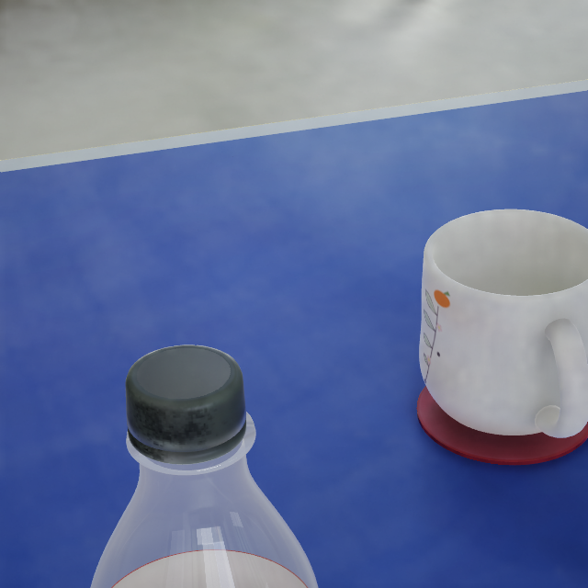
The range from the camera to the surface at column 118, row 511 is 725 millimetres.
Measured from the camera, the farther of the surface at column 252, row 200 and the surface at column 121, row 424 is the surface at column 252, row 200.
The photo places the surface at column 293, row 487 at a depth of 738 millimetres.
